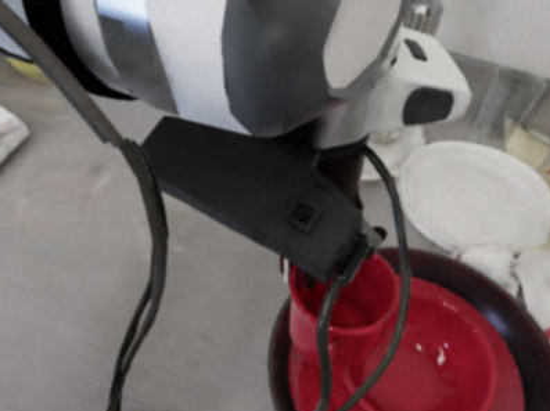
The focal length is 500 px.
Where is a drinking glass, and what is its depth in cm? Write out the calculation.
Position in the image: (522, 89)
Endpoints: (485, 98), (525, 116)
Span in the image = √((525 − 485)² + (116 − 98)²) = 44 px
True span ≈ 6.4 cm
Distance from the camera = focal length × true span / span in the image = 500 × 6.4 / 44 = 72.7 cm
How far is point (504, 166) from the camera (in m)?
0.779
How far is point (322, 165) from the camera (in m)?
0.299
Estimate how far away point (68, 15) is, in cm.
16.2
